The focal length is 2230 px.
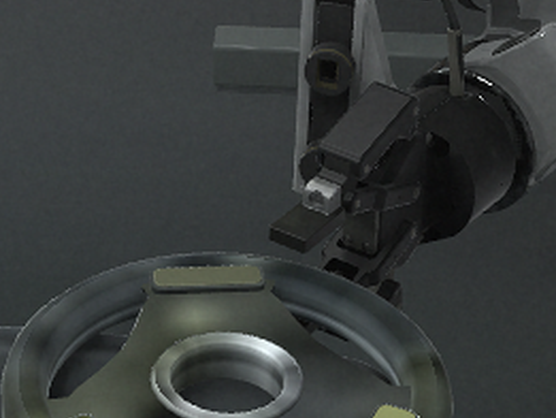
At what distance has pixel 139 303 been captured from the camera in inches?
43.38

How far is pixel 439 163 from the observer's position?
3.904 ft

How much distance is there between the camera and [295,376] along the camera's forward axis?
104.0 centimetres

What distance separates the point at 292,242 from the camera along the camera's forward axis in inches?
43.42

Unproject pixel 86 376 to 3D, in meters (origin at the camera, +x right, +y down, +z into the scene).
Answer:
(-0.092, 0.080, 1.068)

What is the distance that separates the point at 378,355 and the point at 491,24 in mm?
270

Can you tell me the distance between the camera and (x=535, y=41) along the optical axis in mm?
1192

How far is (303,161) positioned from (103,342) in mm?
230

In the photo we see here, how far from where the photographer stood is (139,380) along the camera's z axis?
1.034 metres

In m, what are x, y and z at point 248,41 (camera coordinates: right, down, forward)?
(-0.031, -0.174, 2.325)

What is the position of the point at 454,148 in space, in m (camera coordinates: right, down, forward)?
(0.093, -0.032, 1.184)

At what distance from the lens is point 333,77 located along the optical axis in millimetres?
1257

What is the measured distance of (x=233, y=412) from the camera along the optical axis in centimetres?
105.3

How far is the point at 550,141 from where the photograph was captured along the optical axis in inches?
47.80
